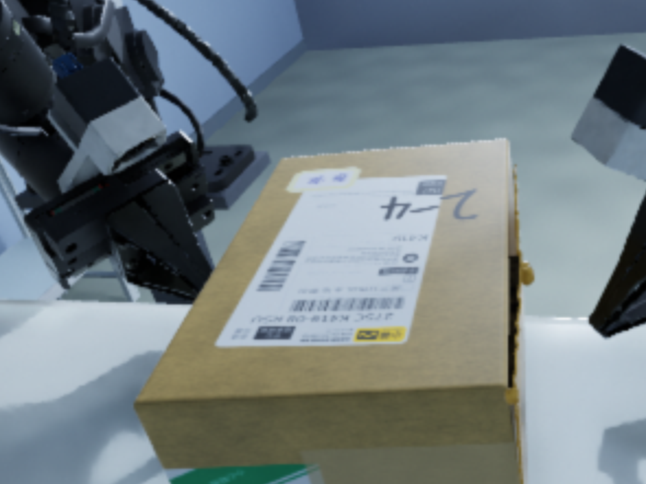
Looking at this photo, is the brown parcel located at column 329, row 395 or the spot at pixel column 397, row 156 farther from where the picture was taken?
a. the brown parcel located at column 329, row 395
b. the spot at pixel column 397, row 156
b.
is the spot at pixel column 450, row 252 nearer to camera compared to the spot at pixel column 64, row 3
a. No
b. Yes
b.
If I'm looking through this camera, how far away is the spot at pixel column 233, row 283?
a. 0.146m
b. 0.217m
c. 0.324m
c.
Please compute the straight-line distance between the brown parcel located at column 329, row 395 and the spot at pixel column 434, row 412.
a. 0.088m
b. 0.036m
c. 0.057m
d. 0.023m
b.
